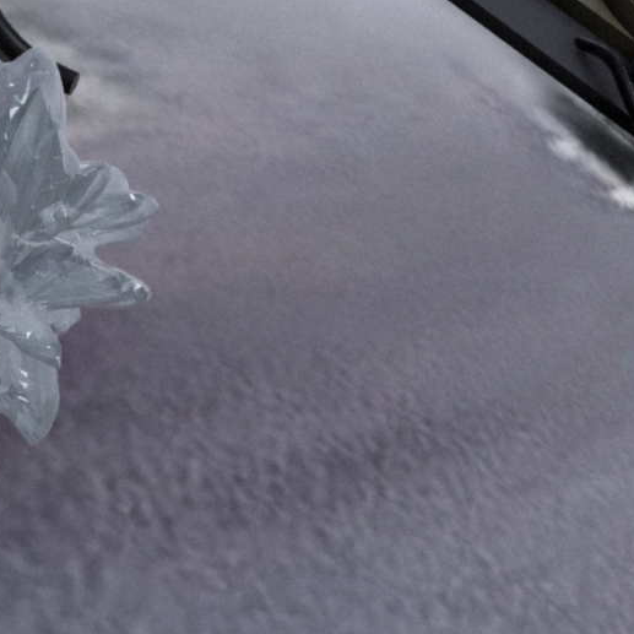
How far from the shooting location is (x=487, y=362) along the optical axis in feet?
0.873

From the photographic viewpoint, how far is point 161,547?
188mm

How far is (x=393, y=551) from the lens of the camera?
21.6 cm

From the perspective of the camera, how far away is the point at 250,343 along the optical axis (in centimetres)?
22.7

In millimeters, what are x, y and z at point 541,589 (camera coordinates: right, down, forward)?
(47, 57, 231)

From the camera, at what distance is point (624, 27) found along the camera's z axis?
0.406 m

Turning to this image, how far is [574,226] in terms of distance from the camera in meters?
0.326

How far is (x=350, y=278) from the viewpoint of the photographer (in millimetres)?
257

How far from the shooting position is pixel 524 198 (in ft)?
1.053

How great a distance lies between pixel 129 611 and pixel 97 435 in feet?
0.108

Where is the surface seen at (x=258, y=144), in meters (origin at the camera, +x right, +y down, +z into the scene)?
(-0.016, -0.045, 0.269)

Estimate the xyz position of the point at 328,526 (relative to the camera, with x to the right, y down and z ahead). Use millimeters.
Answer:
(2, 41, 210)

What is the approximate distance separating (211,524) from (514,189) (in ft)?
0.547

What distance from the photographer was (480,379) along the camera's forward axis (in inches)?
10.26
